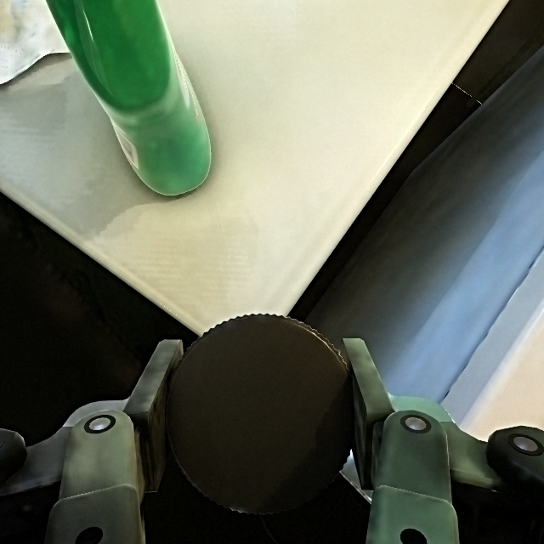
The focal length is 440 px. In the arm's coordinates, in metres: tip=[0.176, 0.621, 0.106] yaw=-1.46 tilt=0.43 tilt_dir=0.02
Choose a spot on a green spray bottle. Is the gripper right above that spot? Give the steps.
Green spray bottle: pixel (169, 152)
Spot straight below the gripper: (259, 349)
Offset right in the picture: about -0.052 m
Offset up in the picture: about 0.111 m
Picture right, in the arm's axes = (cos(yaw), sin(yaw)) = (cos(-1.46), sin(-1.46)) = (0.111, -0.994)
Picture up, in the arm's axes = (-sin(yaw), cos(yaw)) = (0.994, 0.111)
Move = offset right * picture right + offset up * picture up = -0.052 * (0.111, -0.994) + 0.111 * (0.994, 0.111) = (0.105, 0.064) m
New position = tip + move = (0.176, 0.621) + (0.105, 0.064) = (0.281, 0.685) m
Distance to move = sqrt(0.105^2 + 0.064^2) = 0.123 m
Lined up (within 0.02 m)? 0.123 >= 0.02, so no
